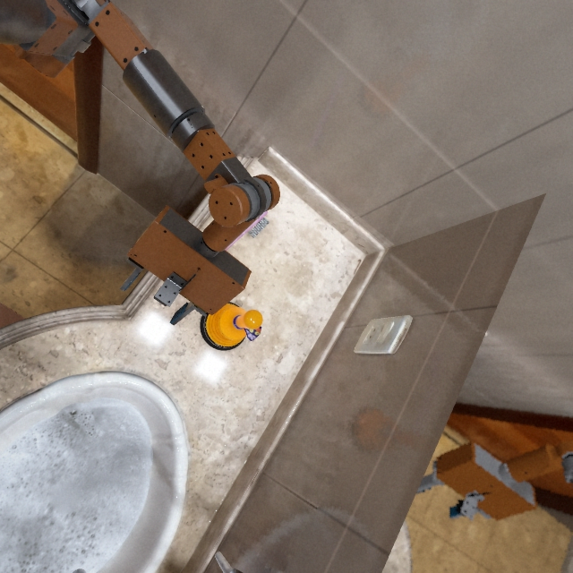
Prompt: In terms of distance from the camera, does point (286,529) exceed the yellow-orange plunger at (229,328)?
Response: No.

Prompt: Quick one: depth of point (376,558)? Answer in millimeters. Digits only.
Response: 497

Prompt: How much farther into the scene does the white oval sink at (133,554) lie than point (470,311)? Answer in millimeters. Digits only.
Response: 183

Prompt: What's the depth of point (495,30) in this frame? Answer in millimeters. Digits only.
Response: 519

